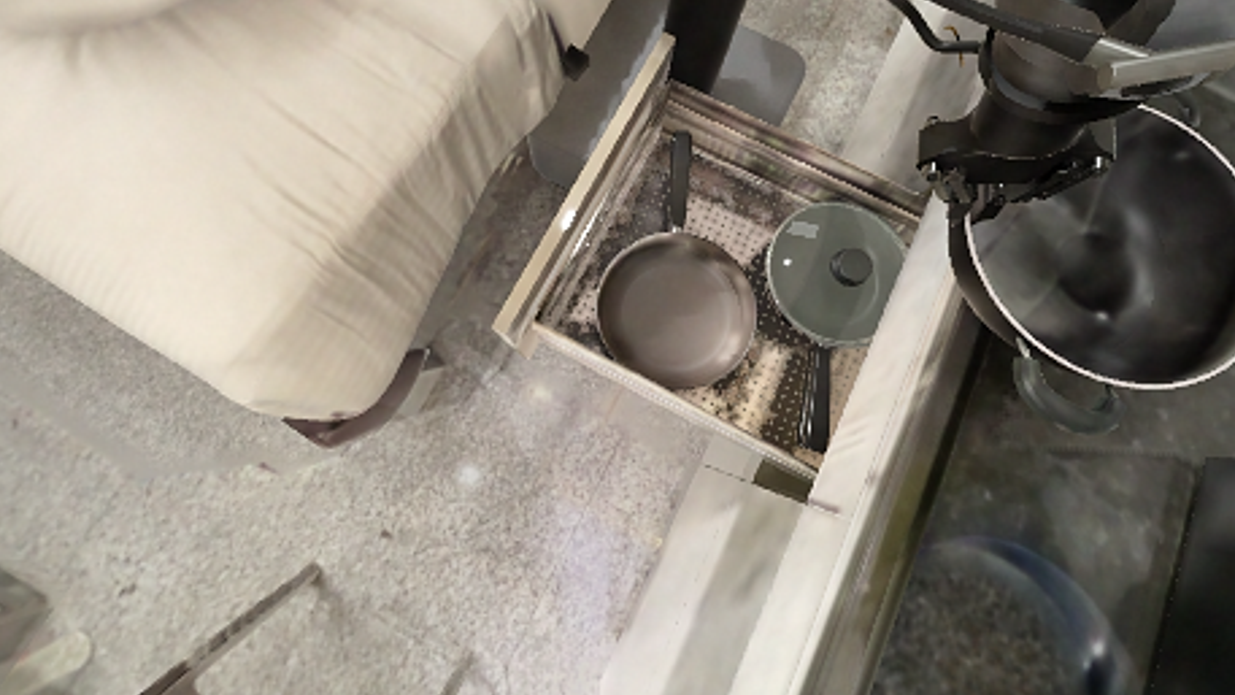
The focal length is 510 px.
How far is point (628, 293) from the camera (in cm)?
79.3
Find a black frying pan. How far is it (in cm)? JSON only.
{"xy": [820, 423], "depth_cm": 67.4}
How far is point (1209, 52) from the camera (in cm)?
13.9
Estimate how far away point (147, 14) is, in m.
0.707
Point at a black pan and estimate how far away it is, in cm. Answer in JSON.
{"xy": [1166, 285], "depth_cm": 41.2}
